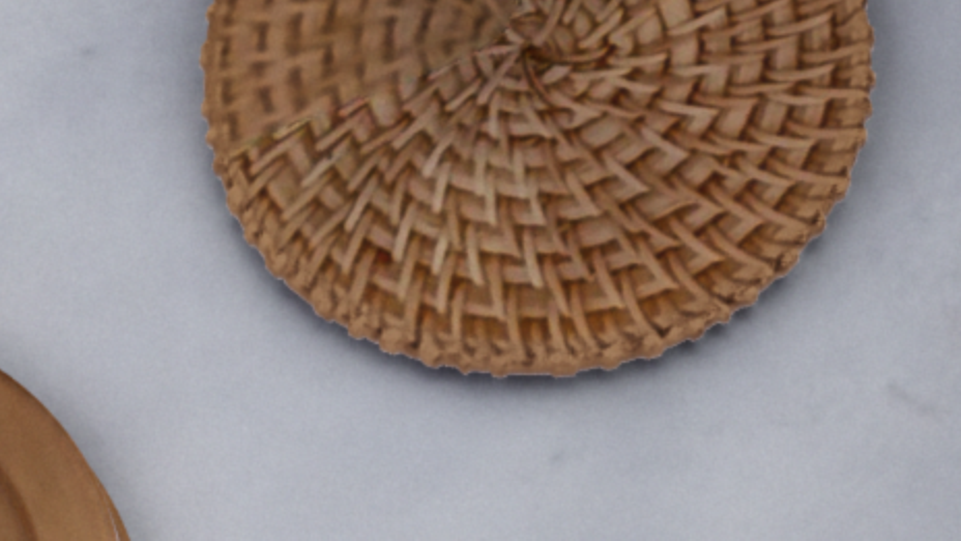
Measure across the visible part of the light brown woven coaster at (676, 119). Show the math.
Physical span: about 10.0 cm
Edges: (203, 91), (871, 63)
Span in the image = sqrt((871 - 203)^2 + (91 - 63)^2) = 669 px
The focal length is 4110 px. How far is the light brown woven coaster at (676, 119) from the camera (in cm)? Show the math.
Distance = focal length * physical span / span in the image = 4110 * 10.0 / 669 = 61.4 cm
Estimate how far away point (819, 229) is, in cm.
60.4
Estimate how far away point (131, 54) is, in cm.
63.6
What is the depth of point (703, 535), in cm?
59.1
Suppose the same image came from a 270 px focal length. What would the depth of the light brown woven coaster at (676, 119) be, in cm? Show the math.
Distance = focal length * physical span / span in the image = 270 * 10.0 / 669 = 4.0 cm
